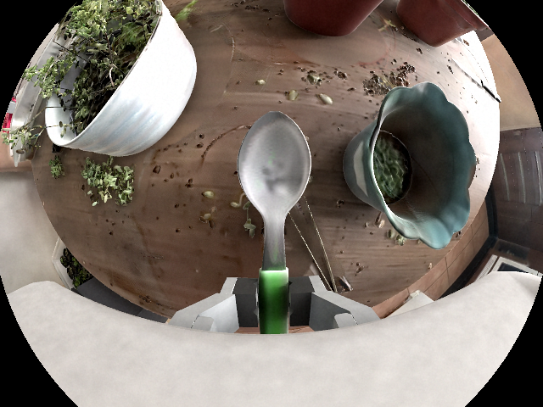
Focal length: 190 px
Seen from the camera, the green handled spoon near (276, 141) lies at a depth of 0.078 meters.
In the real scene, the white planter near (121, 67) and the teal pot near (431, 190) are separated by 0.330 meters, point to point.
Between the spot at (61, 263) and the teal pot near (431, 190), the one lying at greater depth is the spot at (61, 263).
From where the picture was taken, the white planter near (121, 67) is about 0.115 meters away.
The green handled spoon near (276, 141) and the spot at (408, 215) are 0.139 meters apart.
In this image, the spot at (168, 127) is behind the spot at (443, 241) by roughly 0.065 meters.
